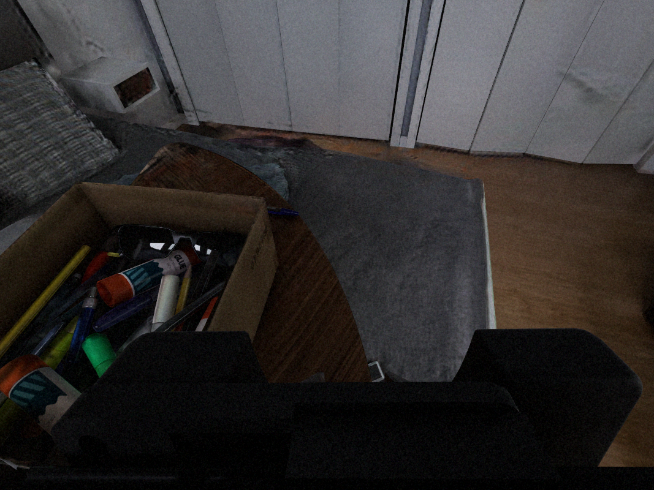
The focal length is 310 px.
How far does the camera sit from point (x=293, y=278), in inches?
~15.0 in
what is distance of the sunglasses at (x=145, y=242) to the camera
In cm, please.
~32.5 cm
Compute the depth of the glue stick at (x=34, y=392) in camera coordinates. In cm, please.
~23.0 cm
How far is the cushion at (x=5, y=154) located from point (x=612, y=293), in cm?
~255.2 cm
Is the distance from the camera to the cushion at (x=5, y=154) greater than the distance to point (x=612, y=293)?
No
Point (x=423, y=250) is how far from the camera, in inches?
~40.3 in
